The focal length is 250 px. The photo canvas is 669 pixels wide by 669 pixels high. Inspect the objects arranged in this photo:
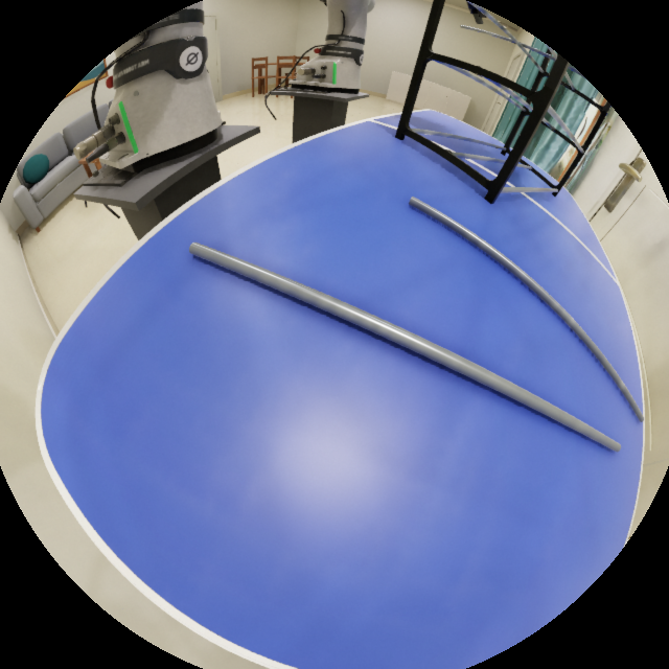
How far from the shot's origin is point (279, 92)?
46.2cm

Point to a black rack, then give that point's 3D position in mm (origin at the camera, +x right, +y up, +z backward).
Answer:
(522, 146), at (198, 198, -153)

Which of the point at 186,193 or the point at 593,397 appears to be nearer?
the point at 593,397

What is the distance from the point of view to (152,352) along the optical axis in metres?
0.111

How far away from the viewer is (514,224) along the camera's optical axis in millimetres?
220

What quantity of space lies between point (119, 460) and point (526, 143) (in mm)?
415

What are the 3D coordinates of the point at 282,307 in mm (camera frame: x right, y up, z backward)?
(-28, 15, -133)

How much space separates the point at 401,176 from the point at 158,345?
267 mm

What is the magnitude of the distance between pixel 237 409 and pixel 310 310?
6.4 cm

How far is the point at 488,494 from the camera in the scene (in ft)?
0.316

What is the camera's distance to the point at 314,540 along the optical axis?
0.083 meters

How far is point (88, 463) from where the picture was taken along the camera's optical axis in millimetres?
76

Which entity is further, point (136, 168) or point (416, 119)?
point (416, 119)

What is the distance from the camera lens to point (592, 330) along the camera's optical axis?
0.165 m

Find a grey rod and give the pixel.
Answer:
(481, 375)

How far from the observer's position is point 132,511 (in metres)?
0.072

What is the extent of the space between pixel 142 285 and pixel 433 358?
0.610ft

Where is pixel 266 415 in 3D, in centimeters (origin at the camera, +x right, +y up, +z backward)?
(-3.1, -3.7, -10.7)

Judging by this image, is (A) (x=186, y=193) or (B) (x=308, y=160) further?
(A) (x=186, y=193)
